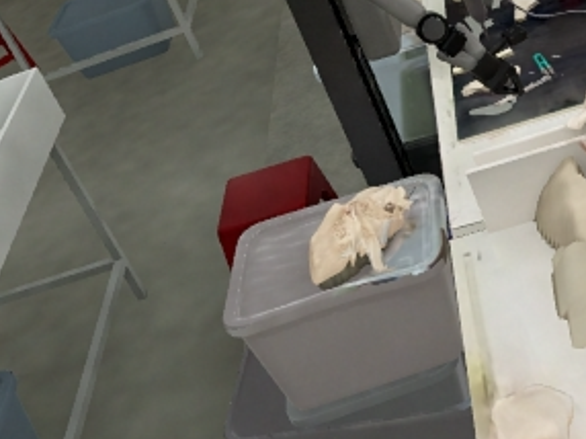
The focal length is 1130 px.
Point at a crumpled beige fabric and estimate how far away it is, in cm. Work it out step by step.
Pixel: (365, 236)
Edges: (309, 250), (403, 223)
Size in pixels = sqrt((403 - 309)^2 + (250 - 223)^2) = 98 px
Physical size ≈ 21.8 cm
Distance = focal length * physical size / size in pixels = 1130 * 21.8 / 98 = 251.4 cm
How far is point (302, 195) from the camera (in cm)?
311.3
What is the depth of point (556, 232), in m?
2.06
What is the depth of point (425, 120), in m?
3.37
